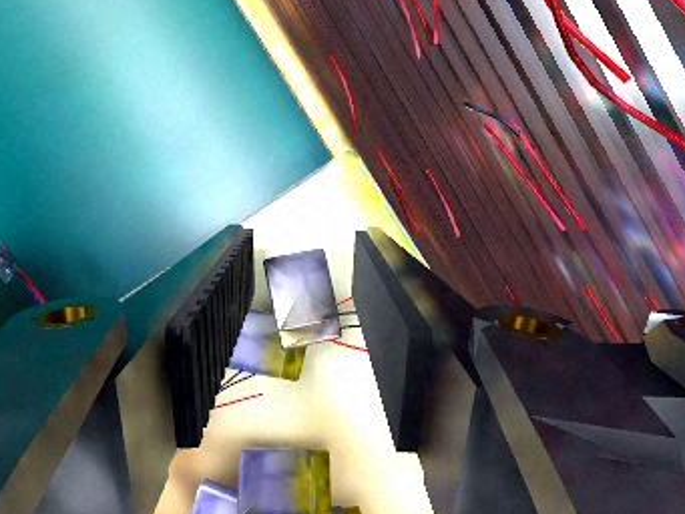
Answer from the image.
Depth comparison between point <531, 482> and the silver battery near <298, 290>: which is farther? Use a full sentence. Of point <531, 482> and the silver battery near <298, 290>, the more remote from the camera is the silver battery near <298, 290>.
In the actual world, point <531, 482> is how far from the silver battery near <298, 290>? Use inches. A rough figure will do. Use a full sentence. The straight-line distance between point <531, 482> and the silver battery near <298, 290> is 4 inches.
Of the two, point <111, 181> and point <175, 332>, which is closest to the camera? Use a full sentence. For point <111, 181> versus point <175, 332>, closer to the camera is point <175, 332>.
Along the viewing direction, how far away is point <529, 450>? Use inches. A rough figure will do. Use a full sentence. Along the camera's viewing axis, point <529, 450> is 1 inch out.
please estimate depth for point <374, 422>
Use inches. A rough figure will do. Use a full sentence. As far as I can tell, point <374, 422> is 5 inches from the camera.
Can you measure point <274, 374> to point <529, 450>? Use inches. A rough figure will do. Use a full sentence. A straight line from point <274, 374> to point <529, 450> would be 4 inches long.
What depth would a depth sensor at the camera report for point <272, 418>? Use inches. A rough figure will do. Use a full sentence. Looking through the camera, point <272, 418> is about 5 inches away.
